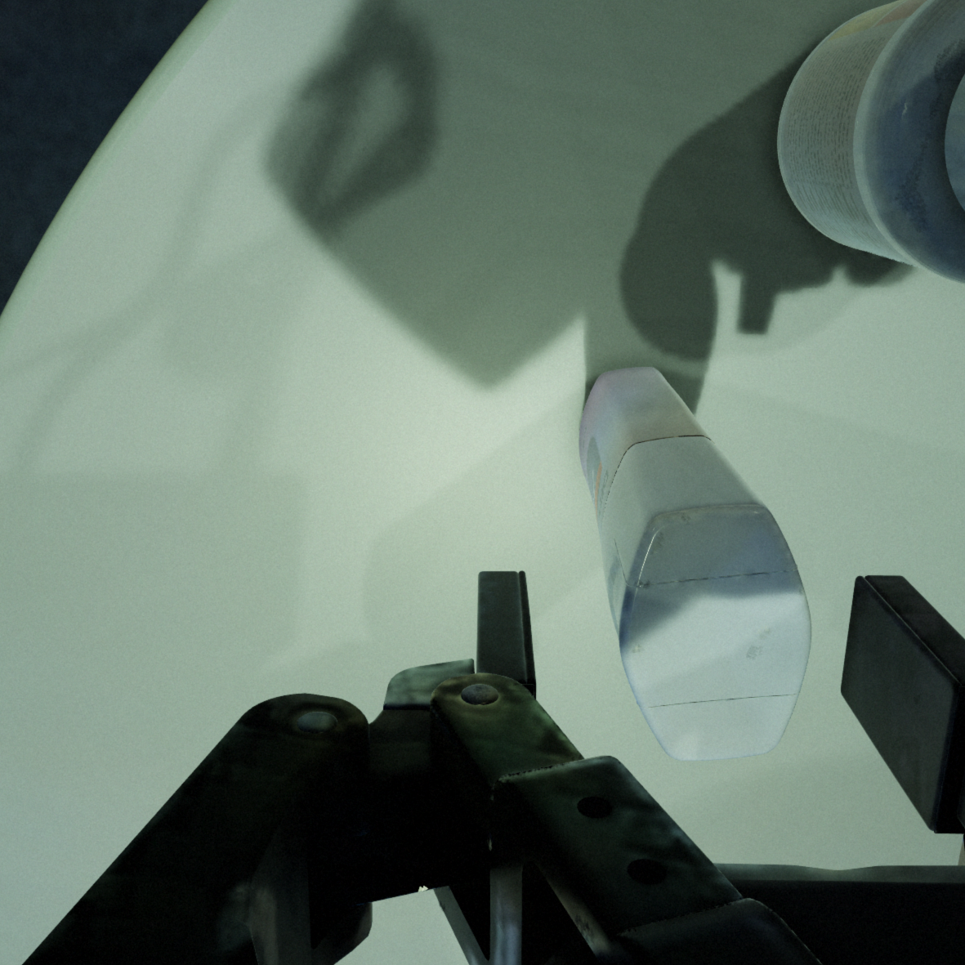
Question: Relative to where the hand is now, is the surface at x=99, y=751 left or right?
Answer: left

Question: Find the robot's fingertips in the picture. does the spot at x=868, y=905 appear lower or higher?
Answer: lower

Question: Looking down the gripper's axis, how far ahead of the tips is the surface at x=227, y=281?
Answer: 118 mm

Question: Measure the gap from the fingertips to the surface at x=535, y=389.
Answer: 119 mm

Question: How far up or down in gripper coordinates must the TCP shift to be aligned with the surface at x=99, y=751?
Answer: 99 mm down

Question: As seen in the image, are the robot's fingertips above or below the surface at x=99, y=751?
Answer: above

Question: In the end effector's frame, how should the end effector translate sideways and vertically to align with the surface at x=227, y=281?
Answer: 96 mm to the left, then 39 mm up

